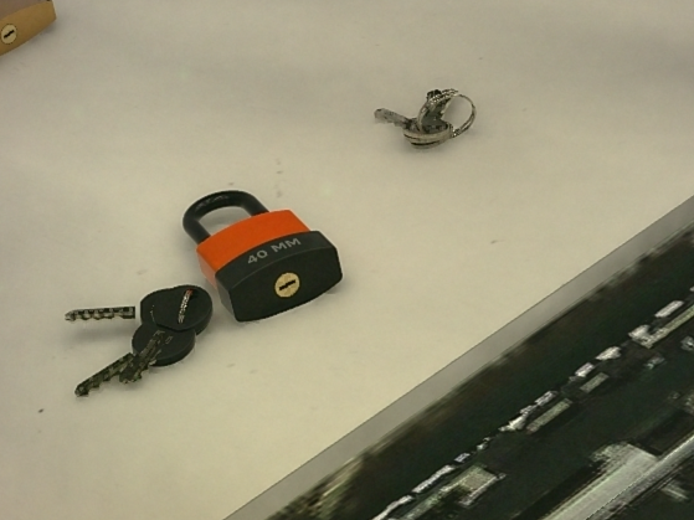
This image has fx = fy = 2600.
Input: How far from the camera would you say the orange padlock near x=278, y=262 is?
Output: 99.0 cm.
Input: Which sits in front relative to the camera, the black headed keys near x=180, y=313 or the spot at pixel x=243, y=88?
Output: The black headed keys near x=180, y=313.
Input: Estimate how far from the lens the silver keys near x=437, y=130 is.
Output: 108.6 cm.
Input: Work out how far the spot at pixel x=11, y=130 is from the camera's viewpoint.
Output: 116.6 cm.
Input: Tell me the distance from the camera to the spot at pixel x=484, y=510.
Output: 87.1 cm.
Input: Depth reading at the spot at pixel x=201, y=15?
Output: 123.7 cm.
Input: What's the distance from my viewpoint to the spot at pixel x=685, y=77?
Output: 110.9 cm.
